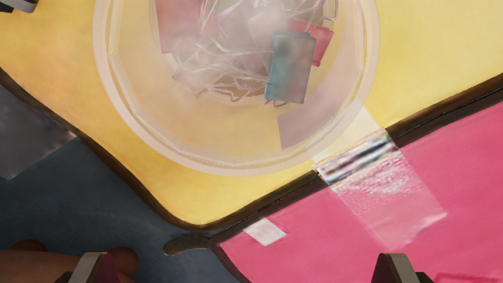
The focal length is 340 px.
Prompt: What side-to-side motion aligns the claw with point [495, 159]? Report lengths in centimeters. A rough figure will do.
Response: 16 centimeters to the right

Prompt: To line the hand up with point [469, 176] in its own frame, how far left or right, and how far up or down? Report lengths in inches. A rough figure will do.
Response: 6 inches to the right, 2 inches down

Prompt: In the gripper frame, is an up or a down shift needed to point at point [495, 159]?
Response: down

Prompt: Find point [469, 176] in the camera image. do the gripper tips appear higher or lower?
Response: lower

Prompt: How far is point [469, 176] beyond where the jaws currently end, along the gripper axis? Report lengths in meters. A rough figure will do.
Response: 0.11 meters

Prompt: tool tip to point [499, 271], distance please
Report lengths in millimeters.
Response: 277 millimeters

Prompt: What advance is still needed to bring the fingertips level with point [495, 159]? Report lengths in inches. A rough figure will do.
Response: 4 inches

